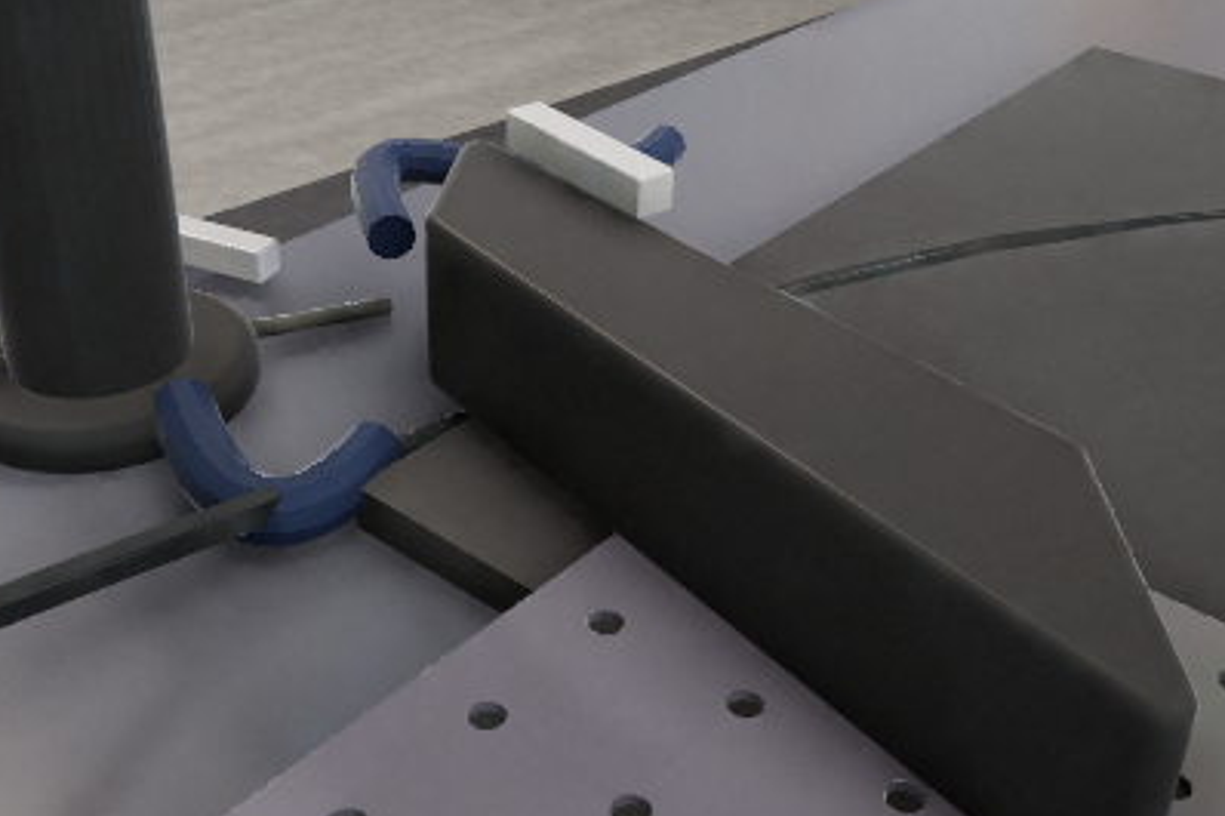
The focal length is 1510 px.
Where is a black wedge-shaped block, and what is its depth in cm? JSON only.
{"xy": [1001, 691], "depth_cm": 18.1}
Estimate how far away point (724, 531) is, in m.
0.218
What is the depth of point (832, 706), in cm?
20.9
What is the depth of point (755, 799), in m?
0.195
